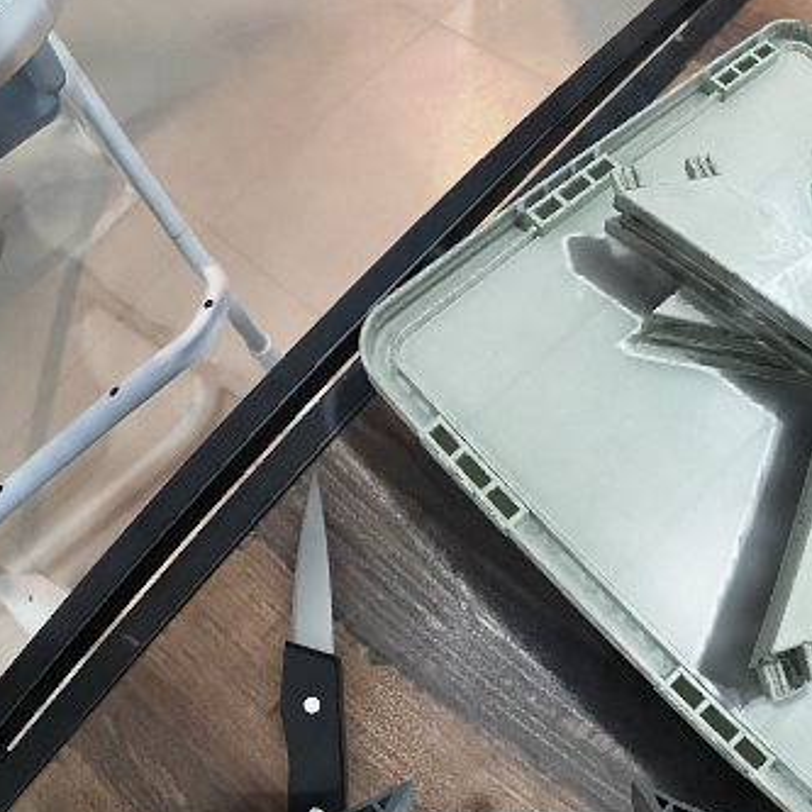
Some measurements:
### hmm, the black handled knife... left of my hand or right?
Aligning the TCP with the black handled knife requires a shift to the left.

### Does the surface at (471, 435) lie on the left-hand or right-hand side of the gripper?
The lateral correction needed for the surface at (471, 435) is to the left.

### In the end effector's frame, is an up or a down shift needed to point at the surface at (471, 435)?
To aim directly at the surface at (471, 435), the end effector must shift, in its own frame, up.

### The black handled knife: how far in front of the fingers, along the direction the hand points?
Depth-wise, along the approach, the black handled knife lies in front of the fingers by 8.1cm.

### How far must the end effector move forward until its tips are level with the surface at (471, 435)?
The forward distance from the fingertips along the approach axis to the surface at (471, 435) is 10.3cm.

